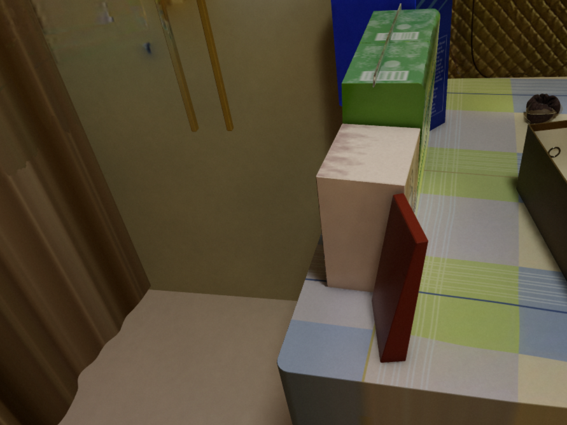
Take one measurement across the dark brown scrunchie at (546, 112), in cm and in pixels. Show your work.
Real span ~ 6.2 cm
Opposite edges: (526, 110), (561, 105)
Span in the image = sqrt((561 - 526)**2 + (110 - 105)**2) = 35 px
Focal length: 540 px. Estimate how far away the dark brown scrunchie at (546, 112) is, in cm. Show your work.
Distance = focal length * real span / span in the image = 540 * 6.2 / 35 = 95.7 cm
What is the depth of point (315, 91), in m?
1.252
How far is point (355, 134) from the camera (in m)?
0.715
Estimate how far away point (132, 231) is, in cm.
171.2
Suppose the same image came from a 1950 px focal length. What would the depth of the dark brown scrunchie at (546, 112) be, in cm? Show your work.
Distance = focal length * real span / span in the image = 1950 * 6.2 / 35 = 345.4 cm
